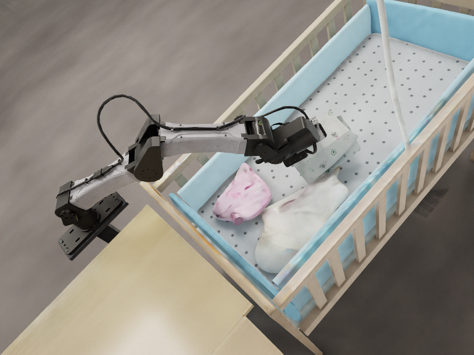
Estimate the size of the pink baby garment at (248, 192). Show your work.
Actual size ≈ 16.4 cm
Endpoints: (229, 220), (259, 177)
Apparent size = sqrt((259 - 229)^2 + (220 - 177)^2) = 52 px
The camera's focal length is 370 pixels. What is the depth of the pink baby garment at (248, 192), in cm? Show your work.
Distance = focal length * actual size / apparent size = 370 * 16.4 / 52 = 116.7 cm
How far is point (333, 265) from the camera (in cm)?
89.9
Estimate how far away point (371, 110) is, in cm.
117.5
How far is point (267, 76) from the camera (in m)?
1.157
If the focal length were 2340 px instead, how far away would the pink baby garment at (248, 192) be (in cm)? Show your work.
Distance = focal length * actual size / apparent size = 2340 * 16.4 / 52 = 738.0 cm
